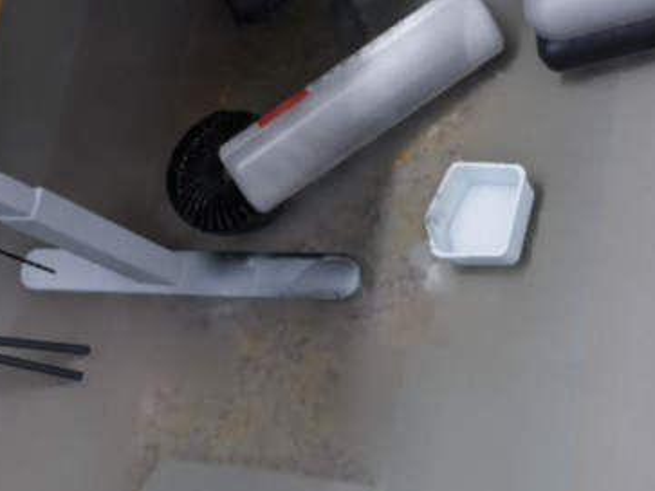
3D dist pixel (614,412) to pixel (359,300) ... 0.4 m.
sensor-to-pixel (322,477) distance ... 1.7 m.
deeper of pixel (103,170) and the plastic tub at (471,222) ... Pixel (103,170).
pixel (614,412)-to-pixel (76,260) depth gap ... 0.5 m.
